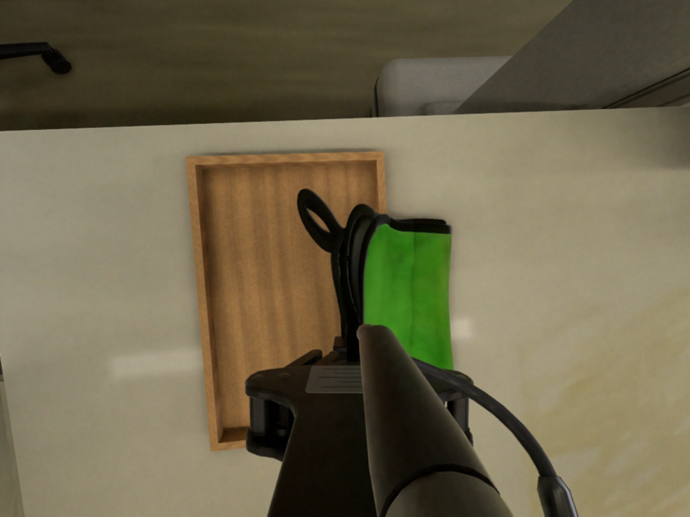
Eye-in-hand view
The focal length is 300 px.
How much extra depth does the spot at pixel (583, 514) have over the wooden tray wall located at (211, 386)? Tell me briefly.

Just about 8 centimetres.

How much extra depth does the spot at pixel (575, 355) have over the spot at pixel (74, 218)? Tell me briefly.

Just about 6 centimetres.

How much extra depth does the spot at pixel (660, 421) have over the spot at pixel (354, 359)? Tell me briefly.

Just about 21 centimetres.

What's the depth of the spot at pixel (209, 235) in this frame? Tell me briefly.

Its depth is about 31 centimetres.

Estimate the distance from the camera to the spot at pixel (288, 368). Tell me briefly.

Roughly 13 centimetres.

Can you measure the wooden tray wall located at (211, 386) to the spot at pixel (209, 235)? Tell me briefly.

Best guess: 15 centimetres.

